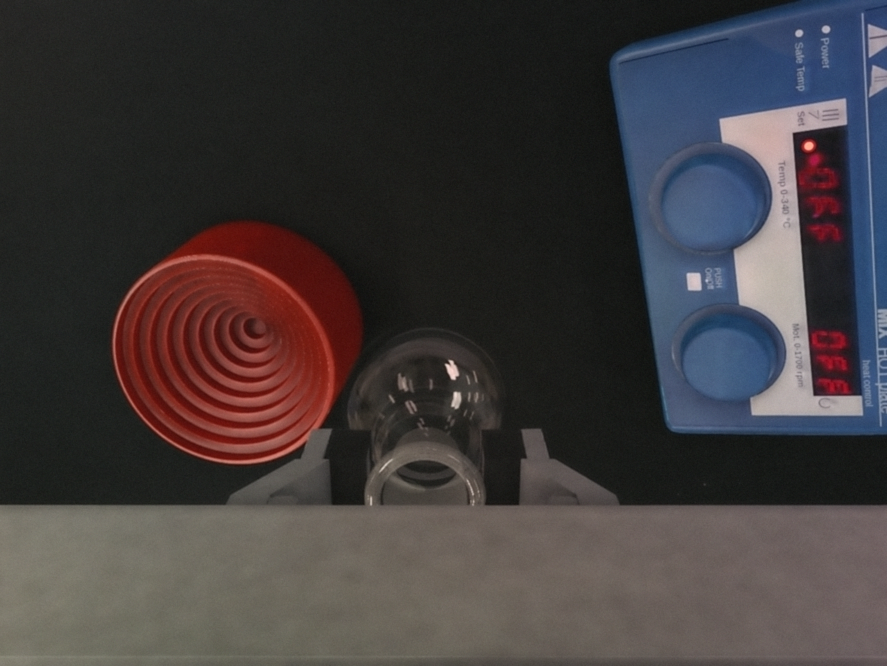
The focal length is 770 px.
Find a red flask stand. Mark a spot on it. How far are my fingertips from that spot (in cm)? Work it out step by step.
Where the fingertips would meet: pixel (427, 452), depth ≈ 18.9 cm
Red flask stand: pixel (260, 304), depth ≈ 33.1 cm
Ahead = object depth − fingertip depth = 33.1 − 18.9 = 14.2 cm
Right of the fingertips ≈ -7.5 cm
Down from the fingertips ≈ -4.2 cm
Distance = √(ahead² + right² + down²) = √(14.2² + (-7.5)² + (-4.2)²) = 16.6 cm
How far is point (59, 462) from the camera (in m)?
0.406
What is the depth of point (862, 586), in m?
0.115
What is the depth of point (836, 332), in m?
0.283
